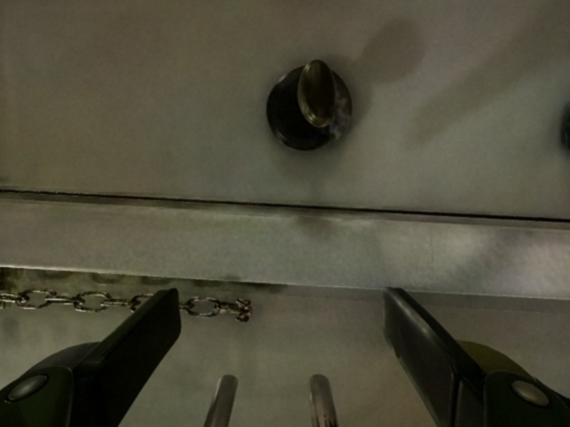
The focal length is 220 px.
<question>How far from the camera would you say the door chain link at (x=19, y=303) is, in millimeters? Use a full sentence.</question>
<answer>From where the picture was taken, the door chain link at (x=19, y=303) is about 145 mm away.</answer>
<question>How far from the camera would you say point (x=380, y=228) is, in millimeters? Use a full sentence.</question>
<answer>From where the picture was taken, point (x=380, y=228) is about 143 mm away.</answer>
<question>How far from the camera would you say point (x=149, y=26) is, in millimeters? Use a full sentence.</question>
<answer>From where the picture was taken, point (x=149, y=26) is about 145 mm away.</answer>
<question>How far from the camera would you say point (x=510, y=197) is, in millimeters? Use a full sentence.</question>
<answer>From where the picture was taken, point (x=510, y=197) is about 150 mm away.</answer>
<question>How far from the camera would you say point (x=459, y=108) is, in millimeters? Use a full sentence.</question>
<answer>From where the picture was taken, point (x=459, y=108) is about 146 mm away.</answer>
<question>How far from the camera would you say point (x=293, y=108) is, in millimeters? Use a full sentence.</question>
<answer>From where the picture was taken, point (x=293, y=108) is about 135 mm away.</answer>
